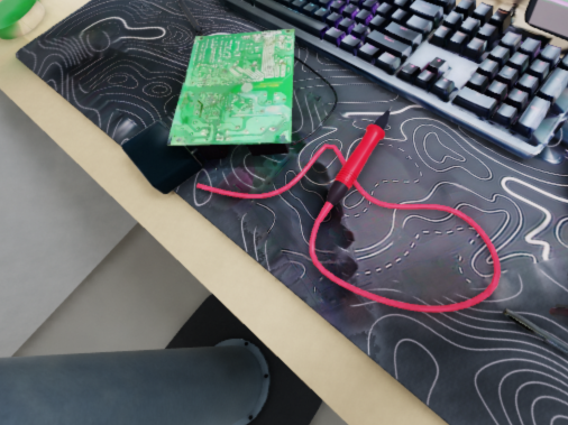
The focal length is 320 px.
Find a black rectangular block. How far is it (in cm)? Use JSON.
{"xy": [147, 145], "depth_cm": 33.2}
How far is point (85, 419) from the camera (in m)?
0.326
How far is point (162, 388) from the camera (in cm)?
45.6
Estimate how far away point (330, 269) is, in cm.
27.2
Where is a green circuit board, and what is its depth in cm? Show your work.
Pixel: (252, 79)
Endpoints: (180, 93), (291, 95)
Apparent span = √((291 − 180)² + (95 − 93)²) = 111 px
True span ≈ 11.1 cm
Distance from the camera = focal length × true span ÷ apparent span = 320 × 11.1 ÷ 111 = 32.0 cm
